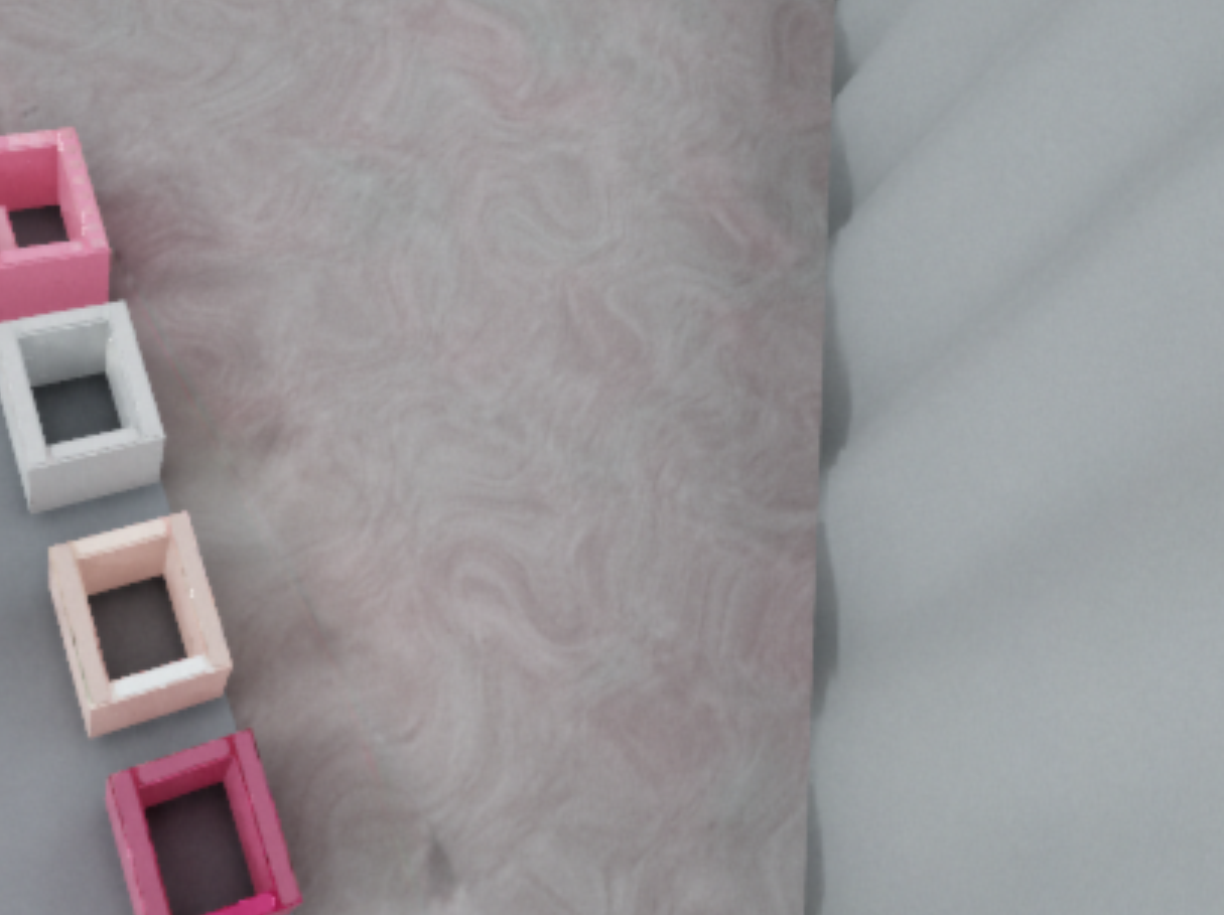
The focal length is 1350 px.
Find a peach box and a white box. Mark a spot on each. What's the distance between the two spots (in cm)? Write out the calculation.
Peach box: at (158, 693), depth ≈ 48.7 cm
White box: at (43, 357), depth ≈ 54.0 cm
Offset in the image plane ≈ 13.8 cm
Depth offset = 54.0 - 48.7 = 5.3 cm
Straight-line distance = sqrt(offset in the image plane^2 + depth offset^2) = sqrt(13.8^2 + 5.3^2) = 14.8 cm
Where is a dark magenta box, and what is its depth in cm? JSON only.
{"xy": [140, 859], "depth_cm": 45.3}
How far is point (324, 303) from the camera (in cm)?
63.3
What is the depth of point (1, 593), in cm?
51.8
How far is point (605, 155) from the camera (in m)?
0.740
